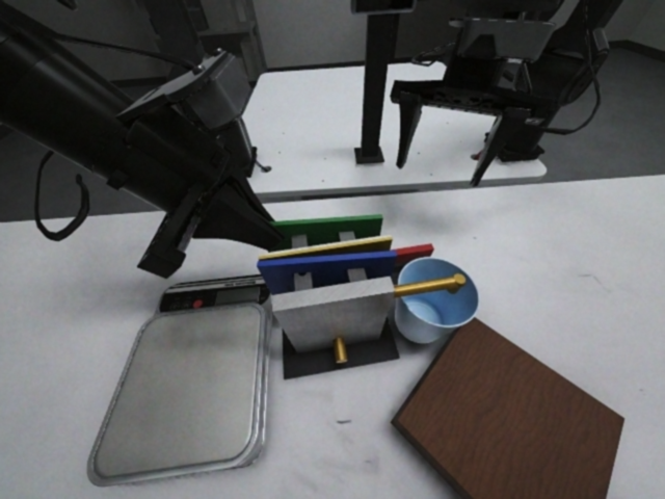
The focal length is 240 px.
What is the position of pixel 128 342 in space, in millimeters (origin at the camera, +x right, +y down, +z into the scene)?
(-254, 116, 298)

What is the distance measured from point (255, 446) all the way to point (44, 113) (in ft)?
0.880

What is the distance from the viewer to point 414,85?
271mm

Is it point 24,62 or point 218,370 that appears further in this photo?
point 218,370

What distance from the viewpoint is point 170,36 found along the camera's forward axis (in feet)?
1.081

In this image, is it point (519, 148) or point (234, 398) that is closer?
point (234, 398)

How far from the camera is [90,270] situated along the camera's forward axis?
1.210ft

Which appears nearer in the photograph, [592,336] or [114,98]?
[114,98]

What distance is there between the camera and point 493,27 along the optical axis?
191mm

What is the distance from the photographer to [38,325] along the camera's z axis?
12.48 inches

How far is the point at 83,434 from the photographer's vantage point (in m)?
0.243

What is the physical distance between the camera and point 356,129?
614mm

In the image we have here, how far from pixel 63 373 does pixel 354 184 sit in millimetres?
493

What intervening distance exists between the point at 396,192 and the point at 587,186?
463 mm

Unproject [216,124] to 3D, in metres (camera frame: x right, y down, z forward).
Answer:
(-0.071, -0.077, 0.147)

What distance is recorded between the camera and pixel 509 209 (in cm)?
40.6

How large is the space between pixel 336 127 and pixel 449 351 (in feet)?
1.916
